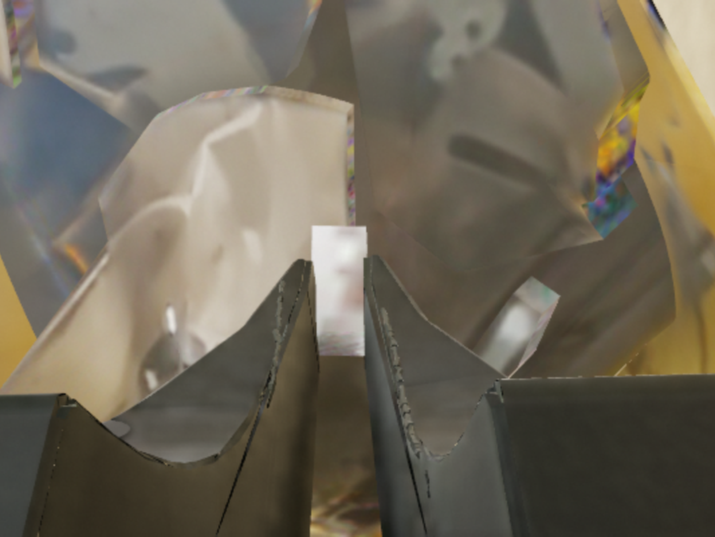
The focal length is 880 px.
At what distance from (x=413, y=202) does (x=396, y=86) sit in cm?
2.6

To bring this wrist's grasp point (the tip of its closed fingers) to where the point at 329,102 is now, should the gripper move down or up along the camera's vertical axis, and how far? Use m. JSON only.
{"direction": "up", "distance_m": 0.026}

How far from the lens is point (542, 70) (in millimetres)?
163

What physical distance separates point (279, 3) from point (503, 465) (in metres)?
0.148

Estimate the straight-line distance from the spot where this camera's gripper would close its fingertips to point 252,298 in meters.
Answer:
0.037

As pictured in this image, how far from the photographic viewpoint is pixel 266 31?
0.171m

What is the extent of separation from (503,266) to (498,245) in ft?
0.062

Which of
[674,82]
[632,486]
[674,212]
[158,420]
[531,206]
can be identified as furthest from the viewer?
[674,212]

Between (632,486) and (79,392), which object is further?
(79,392)

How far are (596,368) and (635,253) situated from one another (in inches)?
1.43

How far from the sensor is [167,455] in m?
0.064

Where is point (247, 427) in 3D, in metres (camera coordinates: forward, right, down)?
(0.077, -0.010, 0.014)

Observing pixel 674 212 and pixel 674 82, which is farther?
pixel 674 212

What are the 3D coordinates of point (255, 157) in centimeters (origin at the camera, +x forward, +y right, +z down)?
(16.4, -1.9, -2.1)

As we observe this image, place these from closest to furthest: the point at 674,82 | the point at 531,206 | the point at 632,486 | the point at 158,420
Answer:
the point at 632,486 < the point at 158,420 < the point at 674,82 < the point at 531,206

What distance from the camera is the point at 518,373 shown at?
22.6 centimetres

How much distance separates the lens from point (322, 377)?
0.219 metres

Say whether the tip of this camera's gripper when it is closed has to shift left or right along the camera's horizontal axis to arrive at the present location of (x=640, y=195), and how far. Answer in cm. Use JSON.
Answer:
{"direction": "right", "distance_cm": 6.9}

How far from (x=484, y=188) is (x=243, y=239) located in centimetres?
5.1

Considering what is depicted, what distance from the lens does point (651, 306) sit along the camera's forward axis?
22.6cm

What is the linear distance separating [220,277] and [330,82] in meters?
0.053

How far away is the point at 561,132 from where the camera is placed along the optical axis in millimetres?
166

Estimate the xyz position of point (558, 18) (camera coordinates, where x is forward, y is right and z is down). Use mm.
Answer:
(158, 36, -44)

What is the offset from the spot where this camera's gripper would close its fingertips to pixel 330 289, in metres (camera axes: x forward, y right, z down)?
(0.007, -0.001, 0.007)

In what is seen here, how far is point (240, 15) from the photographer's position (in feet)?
0.557

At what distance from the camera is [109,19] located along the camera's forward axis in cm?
17.7

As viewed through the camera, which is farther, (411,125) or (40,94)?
(40,94)
